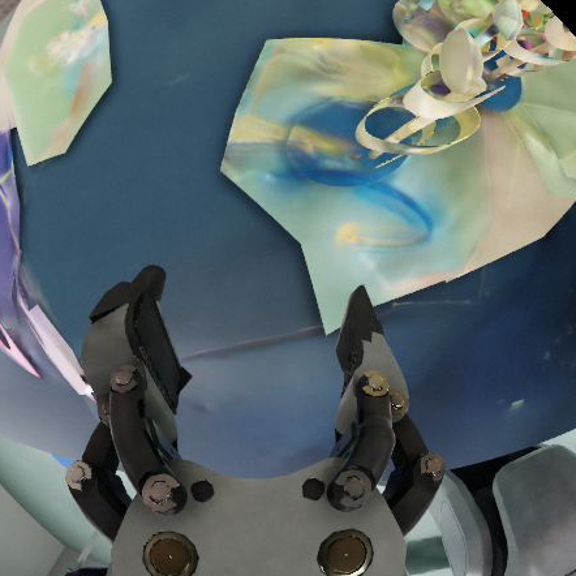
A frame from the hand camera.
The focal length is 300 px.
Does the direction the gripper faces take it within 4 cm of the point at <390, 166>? no
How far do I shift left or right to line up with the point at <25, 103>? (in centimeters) I'd say 19.4 cm to the left.
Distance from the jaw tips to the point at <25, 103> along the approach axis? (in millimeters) Roughly 145 mm ahead of the tips.
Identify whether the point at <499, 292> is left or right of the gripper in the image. Right.
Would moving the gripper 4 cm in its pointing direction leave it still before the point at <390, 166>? yes
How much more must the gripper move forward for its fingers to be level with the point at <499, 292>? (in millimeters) Around 21 mm forward.
